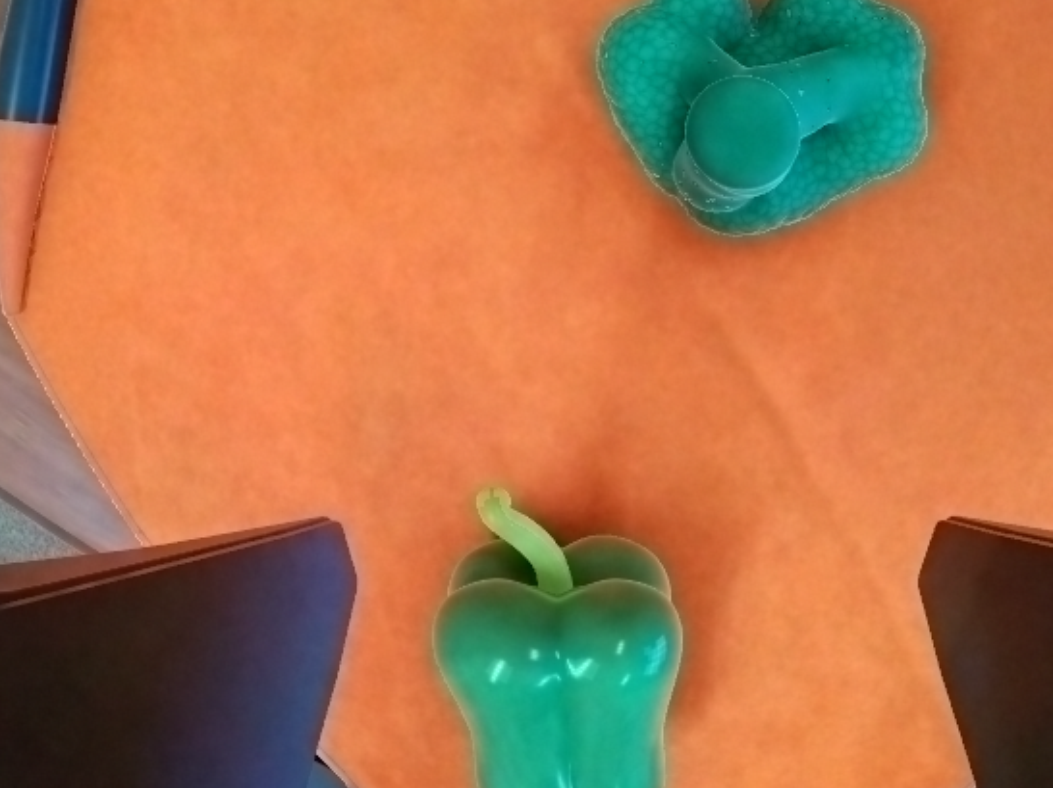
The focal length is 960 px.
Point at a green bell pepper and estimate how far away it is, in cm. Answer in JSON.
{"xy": [550, 750], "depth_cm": 16.4}
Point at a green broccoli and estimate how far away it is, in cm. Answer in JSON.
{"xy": [724, 145], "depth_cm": 13.0}
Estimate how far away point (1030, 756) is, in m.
0.079
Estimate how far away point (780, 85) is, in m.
0.139
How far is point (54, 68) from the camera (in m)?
0.172
